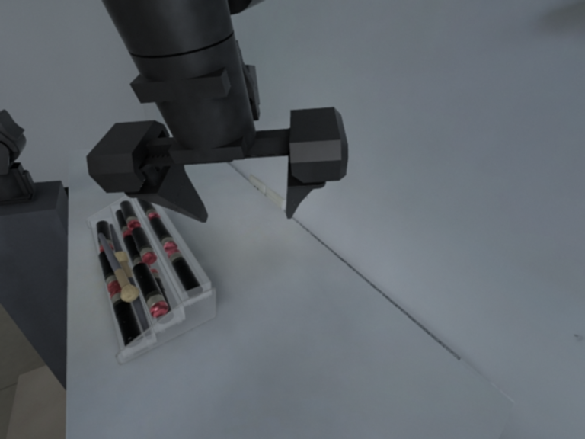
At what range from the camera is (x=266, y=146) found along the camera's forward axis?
0.588 feet

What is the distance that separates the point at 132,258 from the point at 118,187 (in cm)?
21.1

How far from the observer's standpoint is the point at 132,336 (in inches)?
10.49

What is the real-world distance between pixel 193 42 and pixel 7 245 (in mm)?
620

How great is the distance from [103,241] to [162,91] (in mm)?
344

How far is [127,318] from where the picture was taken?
283mm

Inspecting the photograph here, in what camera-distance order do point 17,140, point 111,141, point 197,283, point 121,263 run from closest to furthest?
point 111,141
point 197,283
point 121,263
point 17,140

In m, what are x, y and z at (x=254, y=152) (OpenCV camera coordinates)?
(-0.029, -0.051, 0.184)

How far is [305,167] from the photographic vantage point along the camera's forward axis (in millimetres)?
162

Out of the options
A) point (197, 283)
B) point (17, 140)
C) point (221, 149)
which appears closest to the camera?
point (221, 149)

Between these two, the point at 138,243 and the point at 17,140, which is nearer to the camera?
the point at 138,243

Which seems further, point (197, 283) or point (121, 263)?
point (121, 263)

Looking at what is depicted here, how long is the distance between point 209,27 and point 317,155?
8.6 centimetres

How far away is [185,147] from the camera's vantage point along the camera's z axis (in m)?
0.16

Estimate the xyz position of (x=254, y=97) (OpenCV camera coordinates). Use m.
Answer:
(-0.028, -0.090, 0.177)

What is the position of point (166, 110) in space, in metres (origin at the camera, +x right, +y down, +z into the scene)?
(-0.072, -0.063, 0.138)

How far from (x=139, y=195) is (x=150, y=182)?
0.01 meters

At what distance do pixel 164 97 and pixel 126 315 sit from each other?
0.27 metres

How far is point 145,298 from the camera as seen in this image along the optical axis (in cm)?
27.6

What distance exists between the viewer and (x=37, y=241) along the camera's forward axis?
0.48 m

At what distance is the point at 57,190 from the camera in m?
0.52

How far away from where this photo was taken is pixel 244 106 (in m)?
0.15
